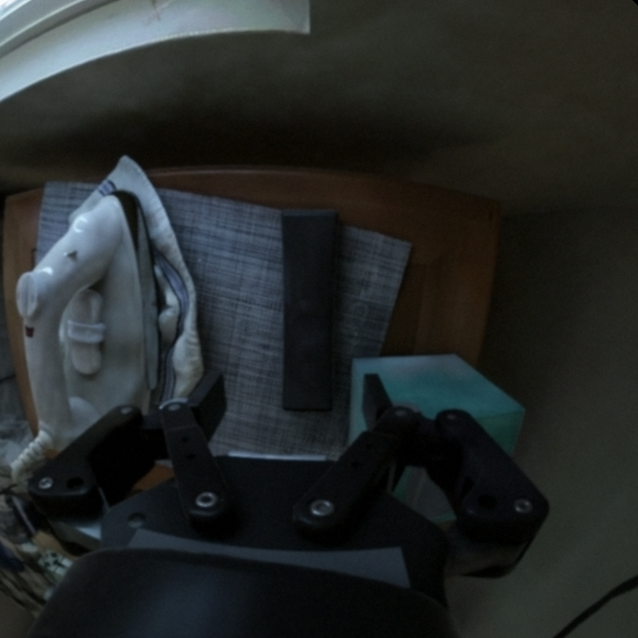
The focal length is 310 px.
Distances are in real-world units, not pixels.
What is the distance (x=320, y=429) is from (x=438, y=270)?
0.695 feet

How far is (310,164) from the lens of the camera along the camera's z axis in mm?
506

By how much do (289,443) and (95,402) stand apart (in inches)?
8.38

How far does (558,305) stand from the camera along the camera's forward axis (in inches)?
18.73

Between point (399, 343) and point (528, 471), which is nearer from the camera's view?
point (399, 343)

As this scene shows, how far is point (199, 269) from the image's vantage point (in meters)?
0.293

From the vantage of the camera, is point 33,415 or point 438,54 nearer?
point 438,54

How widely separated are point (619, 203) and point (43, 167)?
1.013 meters

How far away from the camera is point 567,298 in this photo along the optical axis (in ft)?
1.472

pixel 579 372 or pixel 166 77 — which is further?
pixel 579 372

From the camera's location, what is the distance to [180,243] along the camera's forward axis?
0.937 ft

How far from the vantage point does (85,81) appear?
170mm

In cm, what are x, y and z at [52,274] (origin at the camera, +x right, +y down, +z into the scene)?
(-19.1, -3.3, 16.6)

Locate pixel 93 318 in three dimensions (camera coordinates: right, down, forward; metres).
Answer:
(-0.196, -0.001, 0.225)

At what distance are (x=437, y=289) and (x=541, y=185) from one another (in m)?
0.295

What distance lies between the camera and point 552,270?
0.496 meters

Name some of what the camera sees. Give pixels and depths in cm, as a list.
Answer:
- dark gray remote control [316,339]: 28.4 cm
- white clothes iron [113,305]: 24.1 cm

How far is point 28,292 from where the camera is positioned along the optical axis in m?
0.150
